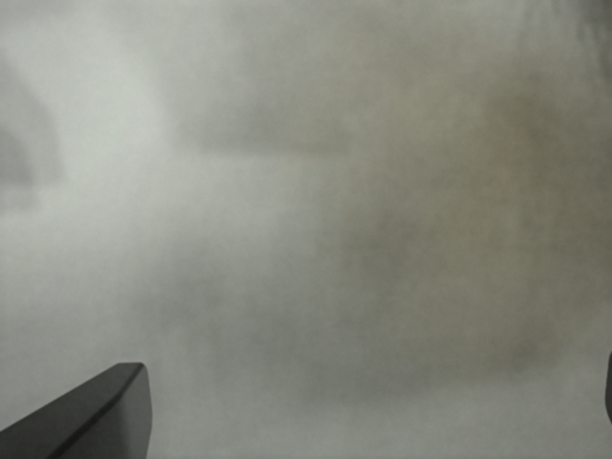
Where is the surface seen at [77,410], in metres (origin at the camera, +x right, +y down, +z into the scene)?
(-0.027, 0.021, 0.086)

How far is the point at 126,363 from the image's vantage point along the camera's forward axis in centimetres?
10.4

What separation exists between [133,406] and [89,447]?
0.015 meters

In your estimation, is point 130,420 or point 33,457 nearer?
point 33,457

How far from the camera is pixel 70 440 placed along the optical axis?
78 mm

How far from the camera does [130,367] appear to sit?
0.334 ft

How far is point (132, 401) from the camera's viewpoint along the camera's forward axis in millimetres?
97

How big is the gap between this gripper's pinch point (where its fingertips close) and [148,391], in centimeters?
3.4

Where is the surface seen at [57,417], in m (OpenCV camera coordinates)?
(-0.029, 0.022, 0.084)

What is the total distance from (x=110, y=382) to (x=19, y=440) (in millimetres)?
18

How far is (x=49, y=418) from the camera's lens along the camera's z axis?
8.4 cm

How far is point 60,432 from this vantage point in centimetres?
8.0

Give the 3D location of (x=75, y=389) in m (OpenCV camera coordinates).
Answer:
(-0.030, 0.021, 0.093)

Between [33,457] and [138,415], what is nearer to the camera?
[33,457]

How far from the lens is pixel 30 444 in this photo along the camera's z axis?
0.252ft

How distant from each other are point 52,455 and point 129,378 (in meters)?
0.024

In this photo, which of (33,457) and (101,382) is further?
(101,382)

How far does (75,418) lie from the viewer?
84 mm

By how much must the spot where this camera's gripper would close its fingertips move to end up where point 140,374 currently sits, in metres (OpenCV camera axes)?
(-0.034, -0.003, -0.007)

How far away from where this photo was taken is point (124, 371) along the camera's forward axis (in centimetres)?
10.0
